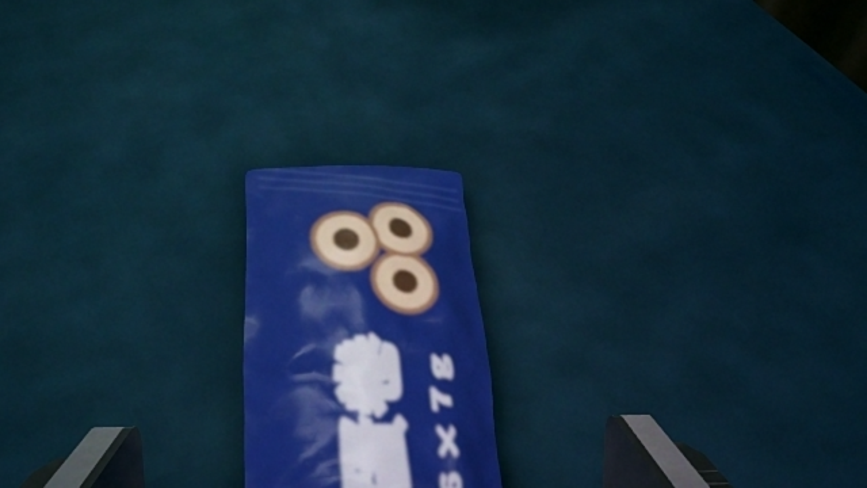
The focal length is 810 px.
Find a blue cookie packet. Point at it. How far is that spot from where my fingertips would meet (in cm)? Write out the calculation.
Where the fingertips would meet: at (377, 460), depth ≈ 14.8 cm
Blue cookie packet: at (379, 414), depth ≈ 19.0 cm
Forward = object depth - fingertip depth = 19.0 - 14.8 = 4.2 cm
Right of the fingertips ≈ -0.2 cm
Down from the fingertips ≈ 0.0 cm
Distance = sqrt(forward^2 + right^2 + down^2) = sqrt(4.2^2 + (-0.2)^2 + 0.0^2) = 4.2 cm
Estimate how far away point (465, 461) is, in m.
0.19
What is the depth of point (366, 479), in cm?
18.1
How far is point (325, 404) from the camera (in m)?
0.19
